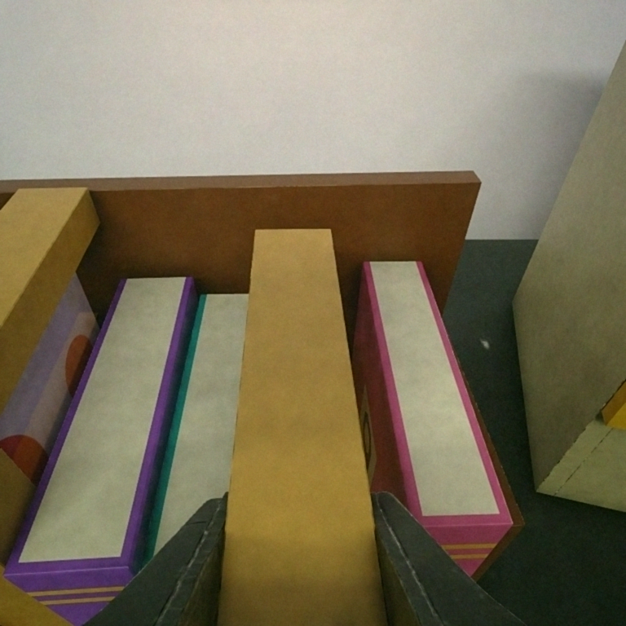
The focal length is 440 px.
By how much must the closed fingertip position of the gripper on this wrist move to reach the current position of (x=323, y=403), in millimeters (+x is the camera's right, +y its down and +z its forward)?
(5, -24, 2)

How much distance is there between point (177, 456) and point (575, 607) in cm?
21.0

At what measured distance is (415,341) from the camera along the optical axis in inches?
6.24

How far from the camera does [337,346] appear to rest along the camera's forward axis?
10.2cm

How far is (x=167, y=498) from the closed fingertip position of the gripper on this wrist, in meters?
0.054

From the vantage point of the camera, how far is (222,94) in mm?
353

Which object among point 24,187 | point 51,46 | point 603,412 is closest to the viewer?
point 24,187

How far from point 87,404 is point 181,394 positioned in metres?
0.028

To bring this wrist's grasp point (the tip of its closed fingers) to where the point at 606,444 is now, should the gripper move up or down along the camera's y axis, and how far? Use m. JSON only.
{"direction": "down", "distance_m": 0.021}

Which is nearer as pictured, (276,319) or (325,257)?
(276,319)

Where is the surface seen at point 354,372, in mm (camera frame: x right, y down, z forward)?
(21, 30, 224)

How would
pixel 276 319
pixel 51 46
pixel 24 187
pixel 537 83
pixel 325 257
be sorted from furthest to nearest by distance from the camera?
1. pixel 537 83
2. pixel 51 46
3. pixel 24 187
4. pixel 325 257
5. pixel 276 319

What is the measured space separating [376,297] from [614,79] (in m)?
0.201

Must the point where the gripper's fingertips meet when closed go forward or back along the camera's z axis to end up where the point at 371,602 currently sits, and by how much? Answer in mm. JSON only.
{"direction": "back", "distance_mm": 25}

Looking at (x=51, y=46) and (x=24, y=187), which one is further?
(x=51, y=46)

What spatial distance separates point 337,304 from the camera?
113mm

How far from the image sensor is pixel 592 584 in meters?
0.221

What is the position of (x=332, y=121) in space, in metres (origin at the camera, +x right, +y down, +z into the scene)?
(0.016, -0.159, 0.369)

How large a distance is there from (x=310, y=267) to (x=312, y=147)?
0.290 meters

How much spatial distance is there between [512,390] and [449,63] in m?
0.250

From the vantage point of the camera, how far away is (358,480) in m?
0.077

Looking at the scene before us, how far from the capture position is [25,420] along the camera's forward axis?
0.136m

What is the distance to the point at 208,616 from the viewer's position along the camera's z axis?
0.200 ft

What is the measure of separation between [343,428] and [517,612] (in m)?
0.198

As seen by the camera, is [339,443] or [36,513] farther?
[36,513]

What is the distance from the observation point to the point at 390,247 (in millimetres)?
189

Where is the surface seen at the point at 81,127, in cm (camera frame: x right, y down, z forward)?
(-19.3, -15.5, 36.9)
